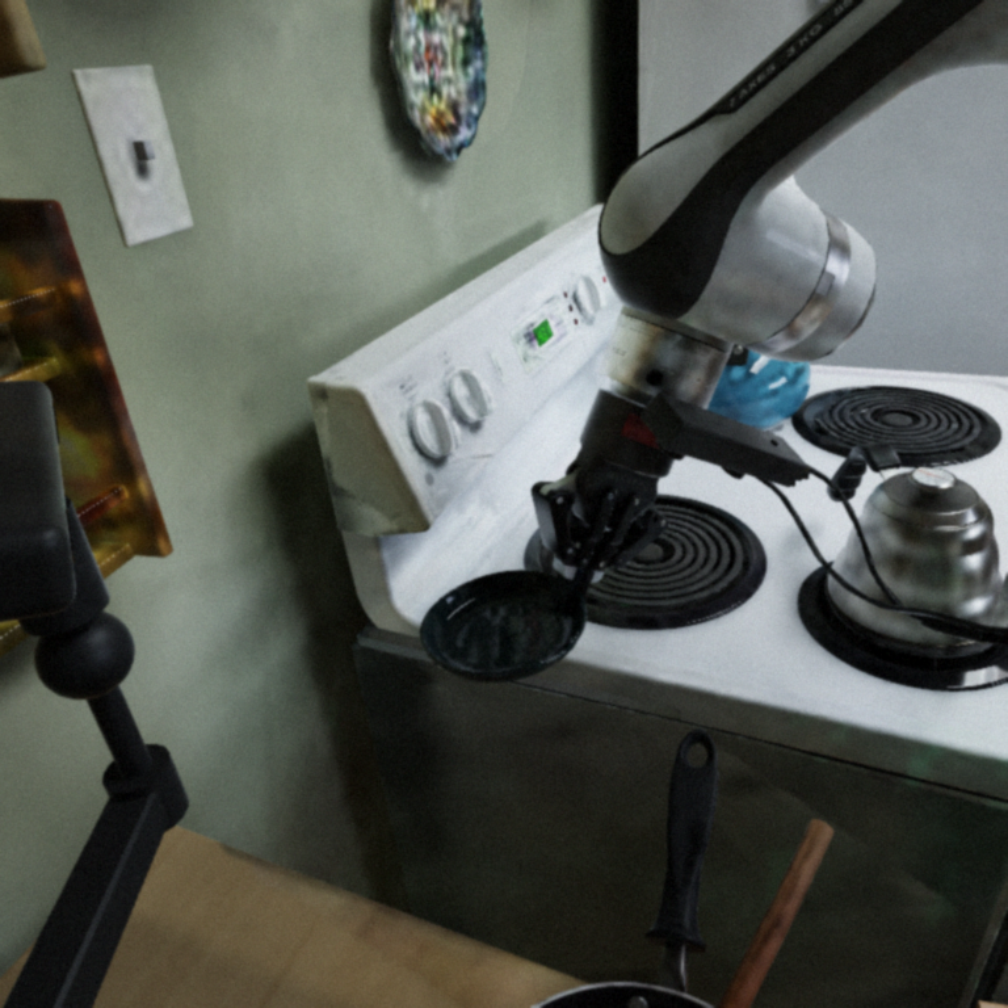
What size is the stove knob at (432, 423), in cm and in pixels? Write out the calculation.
Physical size ≈ 5.3 cm
Endpoints: (420, 399), (447, 454)
Size in the image = √((447 − 420)² + (454 − 399)²) = 61 px
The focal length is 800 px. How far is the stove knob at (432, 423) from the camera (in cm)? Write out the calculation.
Distance from the camera = focal length × physical size / size in the image = 800 × 5.3 / 61 = 69.5 cm
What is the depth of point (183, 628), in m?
0.67
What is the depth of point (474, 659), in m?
0.61
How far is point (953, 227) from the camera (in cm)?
124.7
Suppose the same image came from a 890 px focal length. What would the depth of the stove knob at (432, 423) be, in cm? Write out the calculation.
Distance from the camera = focal length × physical size / size in the image = 890 × 5.3 / 61 = 77.3 cm
